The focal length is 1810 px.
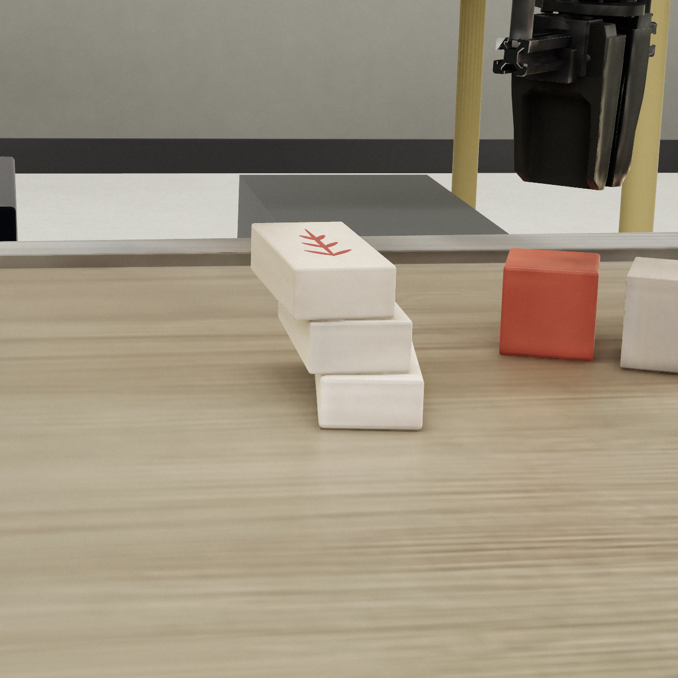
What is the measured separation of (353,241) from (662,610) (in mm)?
171

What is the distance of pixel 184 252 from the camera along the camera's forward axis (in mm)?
661

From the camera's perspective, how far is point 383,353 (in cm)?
47.4

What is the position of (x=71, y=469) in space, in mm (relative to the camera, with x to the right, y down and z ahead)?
(-65, 32, 438)

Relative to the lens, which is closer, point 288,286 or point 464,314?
point 288,286

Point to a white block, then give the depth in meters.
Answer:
(350, 280), 0.469 meters

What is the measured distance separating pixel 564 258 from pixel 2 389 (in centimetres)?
17.8

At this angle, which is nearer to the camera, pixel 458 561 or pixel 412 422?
pixel 458 561

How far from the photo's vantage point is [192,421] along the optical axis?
1.568 ft

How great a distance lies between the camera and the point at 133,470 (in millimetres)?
439

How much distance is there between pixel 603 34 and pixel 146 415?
0.169m

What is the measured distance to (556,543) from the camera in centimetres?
39.9

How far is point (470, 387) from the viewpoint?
0.517m

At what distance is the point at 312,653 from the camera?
1.114ft

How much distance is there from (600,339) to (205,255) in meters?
0.161

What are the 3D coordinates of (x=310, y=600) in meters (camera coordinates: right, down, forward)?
(-0.006, 0.053, 0.364)

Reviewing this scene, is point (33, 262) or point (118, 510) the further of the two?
point (33, 262)

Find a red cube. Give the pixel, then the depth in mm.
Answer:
[540, 312], 547 mm

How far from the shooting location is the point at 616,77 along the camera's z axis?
527 mm
